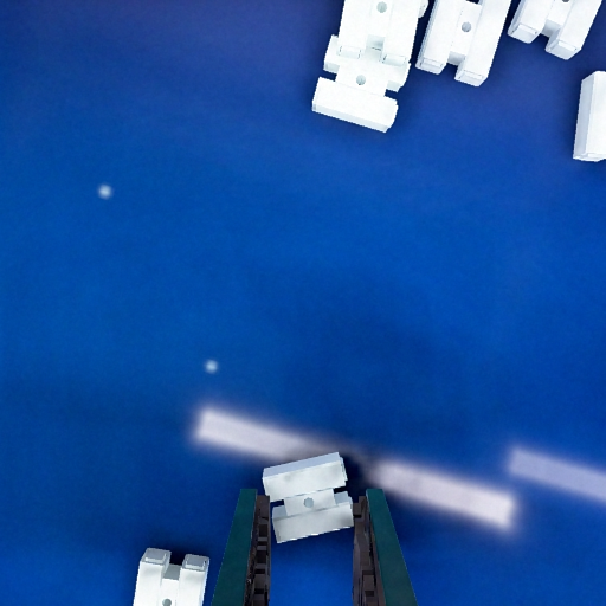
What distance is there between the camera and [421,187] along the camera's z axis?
0.15 m

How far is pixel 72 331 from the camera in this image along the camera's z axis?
154mm

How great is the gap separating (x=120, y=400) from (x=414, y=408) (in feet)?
0.26

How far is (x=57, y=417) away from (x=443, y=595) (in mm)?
117

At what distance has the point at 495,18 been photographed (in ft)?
0.46

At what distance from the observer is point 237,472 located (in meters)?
0.16

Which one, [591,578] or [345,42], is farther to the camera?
[591,578]

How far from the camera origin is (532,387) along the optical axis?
155 millimetres

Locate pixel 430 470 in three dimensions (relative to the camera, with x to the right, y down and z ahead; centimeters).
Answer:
(3.5, 4.6, 15.7)

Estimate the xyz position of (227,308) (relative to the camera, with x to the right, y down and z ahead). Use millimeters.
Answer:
(-20, 1, 154)

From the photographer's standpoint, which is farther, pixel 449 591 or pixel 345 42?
pixel 449 591

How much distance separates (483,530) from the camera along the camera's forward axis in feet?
0.52

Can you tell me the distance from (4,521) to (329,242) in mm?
117

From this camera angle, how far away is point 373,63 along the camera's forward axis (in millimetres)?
142

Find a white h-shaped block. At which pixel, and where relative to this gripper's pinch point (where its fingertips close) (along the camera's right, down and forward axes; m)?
(300, 494), offset (-0.003, -0.010, -0.004)

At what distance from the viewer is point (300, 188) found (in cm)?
15.2

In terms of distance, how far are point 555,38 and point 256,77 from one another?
0.08 metres
